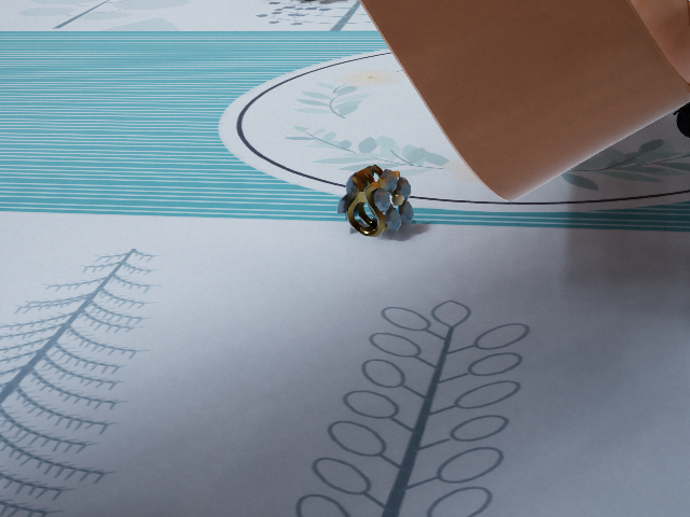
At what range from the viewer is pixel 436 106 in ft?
0.965

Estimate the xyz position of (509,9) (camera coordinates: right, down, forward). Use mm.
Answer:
(34, -51, 283)

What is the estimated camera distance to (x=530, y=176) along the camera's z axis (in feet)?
1.005

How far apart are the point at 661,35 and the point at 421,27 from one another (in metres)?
0.054

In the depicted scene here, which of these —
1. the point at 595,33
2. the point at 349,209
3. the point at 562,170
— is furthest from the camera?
the point at 349,209

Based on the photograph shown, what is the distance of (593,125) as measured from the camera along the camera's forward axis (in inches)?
11.65

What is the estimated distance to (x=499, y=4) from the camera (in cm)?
28.3

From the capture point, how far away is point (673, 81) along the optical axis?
0.290 metres

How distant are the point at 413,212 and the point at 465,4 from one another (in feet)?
0.284

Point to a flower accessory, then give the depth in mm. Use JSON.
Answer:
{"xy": [373, 193], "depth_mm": 357}

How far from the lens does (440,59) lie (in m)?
0.290

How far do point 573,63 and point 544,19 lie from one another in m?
0.011

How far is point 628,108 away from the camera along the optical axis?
0.963ft

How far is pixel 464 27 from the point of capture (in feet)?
0.940

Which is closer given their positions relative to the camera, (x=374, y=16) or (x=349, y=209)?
(x=374, y=16)

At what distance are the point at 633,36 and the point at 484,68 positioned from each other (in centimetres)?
3.1

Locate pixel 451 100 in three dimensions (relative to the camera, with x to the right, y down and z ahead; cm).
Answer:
(2.2, -3.3, 29.3)

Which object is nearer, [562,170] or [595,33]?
[595,33]
